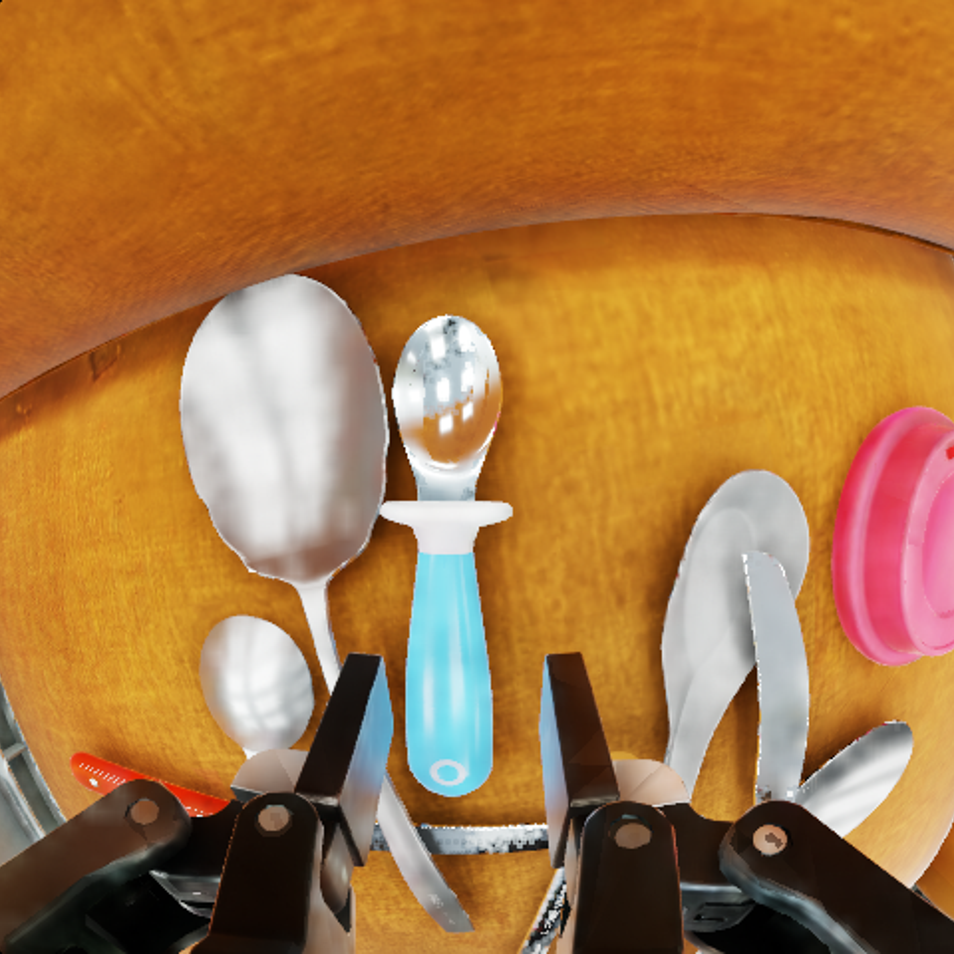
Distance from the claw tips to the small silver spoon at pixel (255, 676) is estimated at 2.7 in.
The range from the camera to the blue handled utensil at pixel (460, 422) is 4.8 in.
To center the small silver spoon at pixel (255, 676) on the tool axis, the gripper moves 2.5 in left and 0.7 in down.
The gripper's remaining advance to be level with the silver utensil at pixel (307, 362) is 1.9 in.
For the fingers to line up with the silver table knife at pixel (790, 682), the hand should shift 3.6 in right.
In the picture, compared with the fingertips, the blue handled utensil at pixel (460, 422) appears higher.
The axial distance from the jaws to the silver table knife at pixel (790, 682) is 0.5 in.
